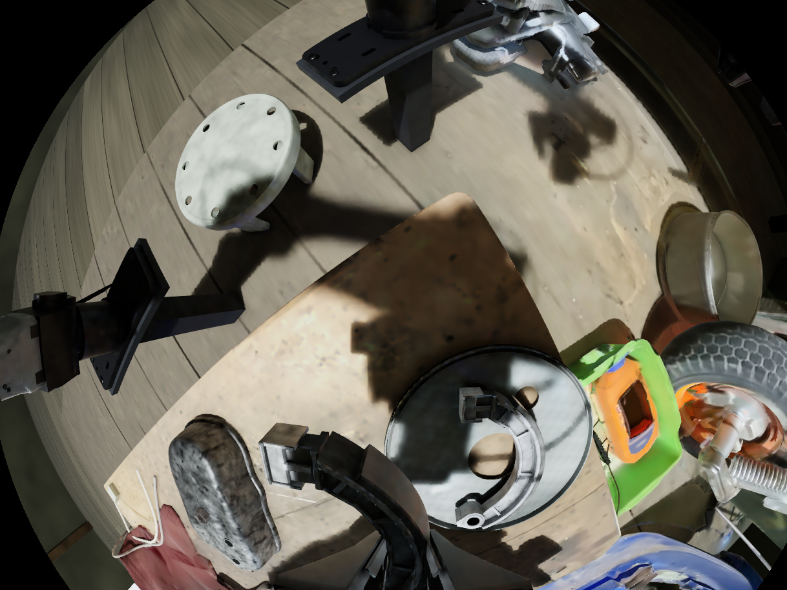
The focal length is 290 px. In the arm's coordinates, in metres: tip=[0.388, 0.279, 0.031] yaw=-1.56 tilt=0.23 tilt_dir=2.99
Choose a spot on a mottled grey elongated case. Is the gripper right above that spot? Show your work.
Mottled grey elongated case: at (216, 459)
Going straight down, the gripper lands at: (414, 445)
Error right in the image ≈ -0.173 m
Error up in the image ≈ -0.015 m
Image right, in the arm's axes = (cos(yaw), sin(yaw)) = (cos(-1.56), sin(-1.56)) = (0.011, -1.000)
Image up, in the arm's axes = (-sin(yaw), cos(yaw)) = (1.000, 0.011)
Move = error right × image right + error up × image up = -0.173 × (0.011, -1.000) + (-0.015) × (1.000, 0.011) = (-0.017, 0.173) m
Goal = tip + move = (0.388, 0.279) + (-0.017, 0.173) = (0.371, 0.452) m
Distance to move = √((-0.017)² + 0.173²) = 0.174 m
Lined up (within 0.02 m)? 0.174 ≥ 0.02, so no
